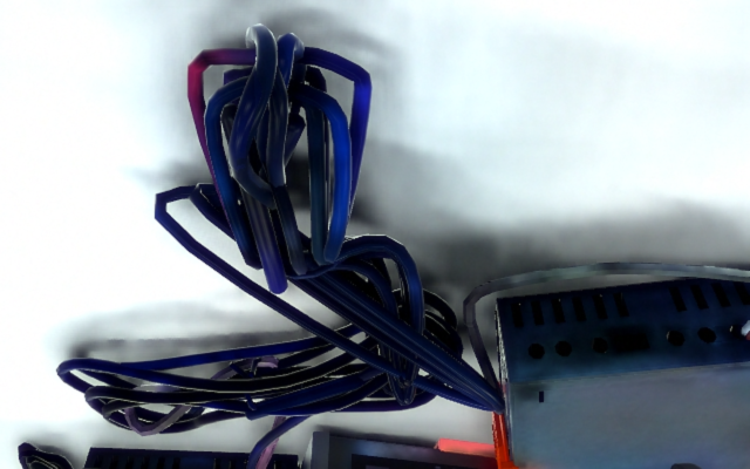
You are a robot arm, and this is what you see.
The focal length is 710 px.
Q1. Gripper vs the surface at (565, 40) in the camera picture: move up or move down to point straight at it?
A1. up

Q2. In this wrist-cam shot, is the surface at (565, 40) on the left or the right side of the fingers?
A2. right

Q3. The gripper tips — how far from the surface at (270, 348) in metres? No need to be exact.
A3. 0.09

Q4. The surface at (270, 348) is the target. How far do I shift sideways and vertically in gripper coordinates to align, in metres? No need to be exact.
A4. left 0.03, down 0.03

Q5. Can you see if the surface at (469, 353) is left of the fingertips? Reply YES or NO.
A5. NO

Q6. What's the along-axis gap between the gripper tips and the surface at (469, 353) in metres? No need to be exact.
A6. 0.09

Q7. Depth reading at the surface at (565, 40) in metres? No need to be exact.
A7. 0.13

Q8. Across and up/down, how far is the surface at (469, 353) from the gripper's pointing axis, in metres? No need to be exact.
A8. right 0.03, down 0.04

